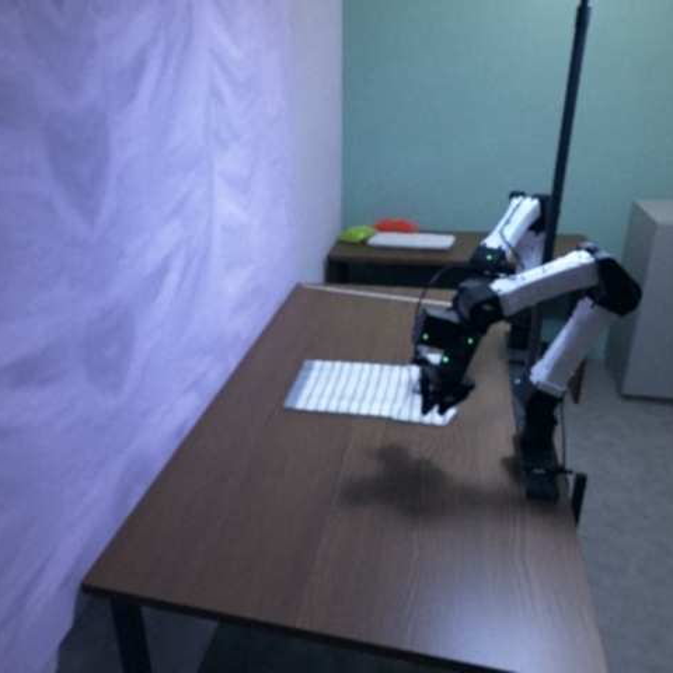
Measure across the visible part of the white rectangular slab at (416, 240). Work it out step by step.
Physical span ≈ 38.4 cm
Edge pixels: (370, 239), (452, 242)
Apparent span = √((452 - 370)² + (242 - 239)²) = 82 px
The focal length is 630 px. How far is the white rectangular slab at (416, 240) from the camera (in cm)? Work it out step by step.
Depth = focal length · physical span / apparent span = 630 · 38.4 / 82 = 295.0 cm
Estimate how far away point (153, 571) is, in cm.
111.2
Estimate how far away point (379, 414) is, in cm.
154.9
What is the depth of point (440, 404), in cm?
133.4
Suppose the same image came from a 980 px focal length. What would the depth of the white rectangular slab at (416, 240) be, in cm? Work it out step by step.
Depth = focal length · physical span / apparent span = 980 · 38.4 / 82 = 458.9 cm
